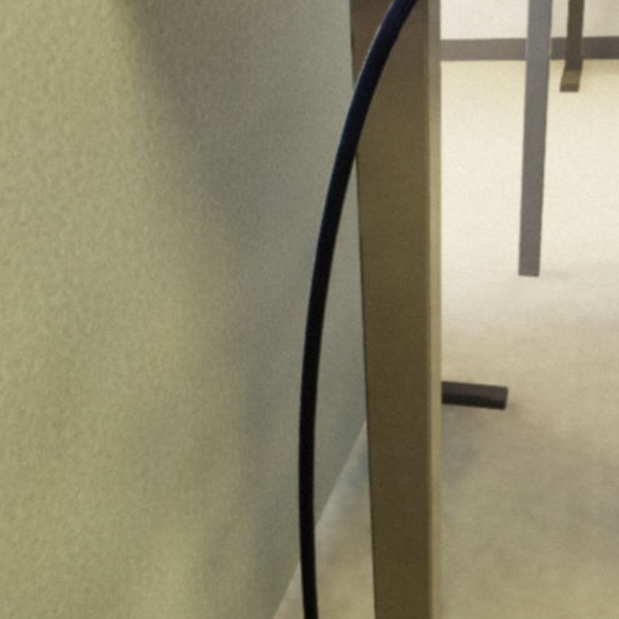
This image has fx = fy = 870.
Compute the norm of the vector from the point at (518, 276) to the point at (316, 507).
Options: 146.0 cm | 82.7 cm
=> 82.7 cm
Which one is deeper in the image, the point at (8, 518) or the point at (518, 276)?
Options: the point at (8, 518) | the point at (518, 276)
=> the point at (518, 276)
Can you measure the point at (8, 518) to the point at (409, 48)?
Options: 30.7 cm | 17.2 cm | 9.6 cm
=> 30.7 cm
